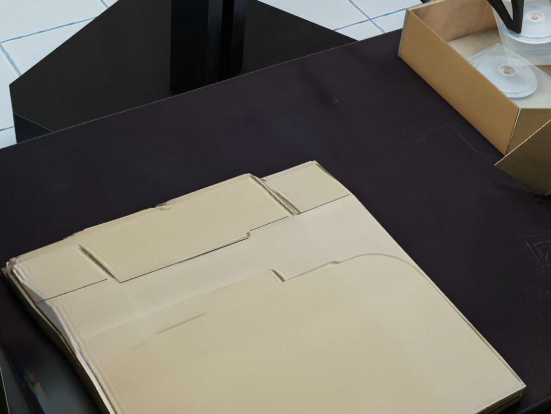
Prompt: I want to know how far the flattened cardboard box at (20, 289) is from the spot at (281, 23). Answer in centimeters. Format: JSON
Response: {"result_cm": 136.8}

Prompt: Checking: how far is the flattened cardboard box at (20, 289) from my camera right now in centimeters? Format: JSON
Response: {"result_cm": 94.7}

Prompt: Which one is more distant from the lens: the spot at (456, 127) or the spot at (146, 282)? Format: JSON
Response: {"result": "spot at (456, 127)"}

